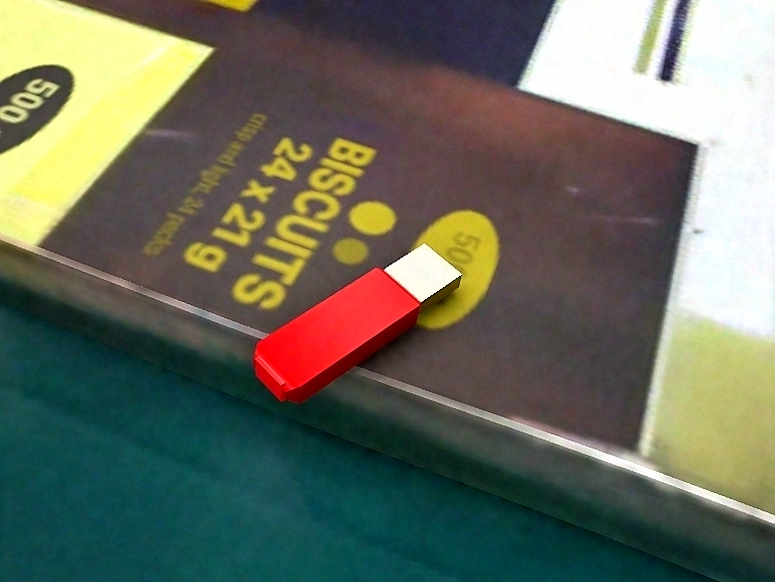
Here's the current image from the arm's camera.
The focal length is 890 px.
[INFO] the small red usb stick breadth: 1.5 centimetres.
